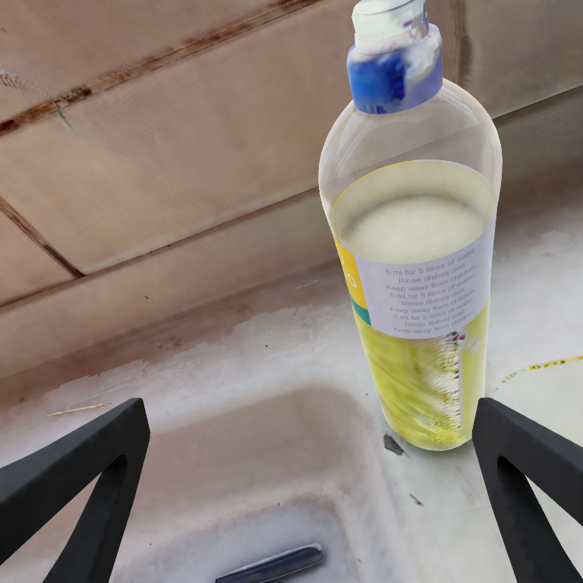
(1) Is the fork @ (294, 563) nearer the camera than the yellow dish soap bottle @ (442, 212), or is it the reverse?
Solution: The yellow dish soap bottle
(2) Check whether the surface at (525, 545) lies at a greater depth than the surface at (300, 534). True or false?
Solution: False
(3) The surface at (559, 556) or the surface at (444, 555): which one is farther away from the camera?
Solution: The surface at (444, 555)
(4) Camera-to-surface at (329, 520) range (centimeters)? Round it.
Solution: About 33 centimetres
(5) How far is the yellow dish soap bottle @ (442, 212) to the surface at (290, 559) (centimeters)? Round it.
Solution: About 30 centimetres
